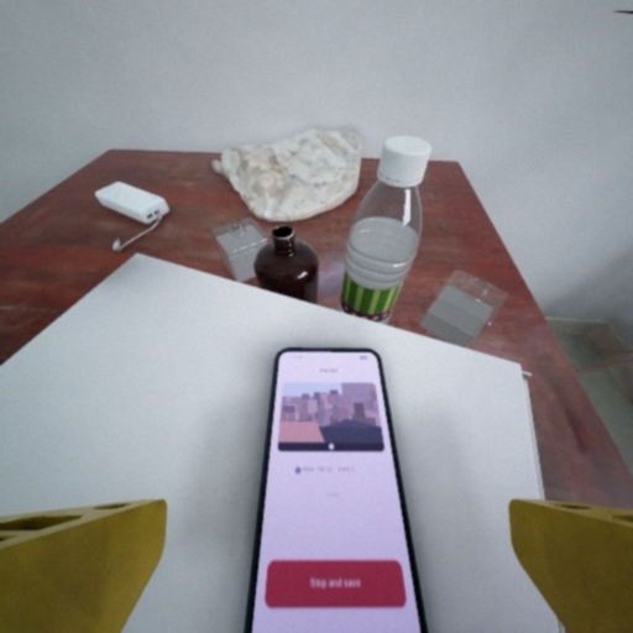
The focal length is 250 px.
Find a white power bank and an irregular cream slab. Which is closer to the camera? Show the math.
White power bank: at (144, 213), depth ≈ 48.4 cm
Irregular cream slab: at (261, 179), depth ≈ 54.4 cm
Compare the depths: 48.4 < 54.4
Answer: white power bank
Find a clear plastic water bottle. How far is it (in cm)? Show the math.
Pixel: (372, 266)
Endpoints: (347, 239), (414, 259)
Size in the image = √((414 - 347)² + (259 - 239)²) = 70 px
True size ≈ 6.2 cm
Distance from the camera = focal length × true size / size in the image = 250 × 6.2 / 70 = 22.1 cm
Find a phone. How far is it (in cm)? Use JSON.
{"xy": [360, 538], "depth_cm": 11.6}
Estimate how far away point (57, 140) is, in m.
0.746
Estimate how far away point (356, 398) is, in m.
0.156
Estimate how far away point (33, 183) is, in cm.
86.4
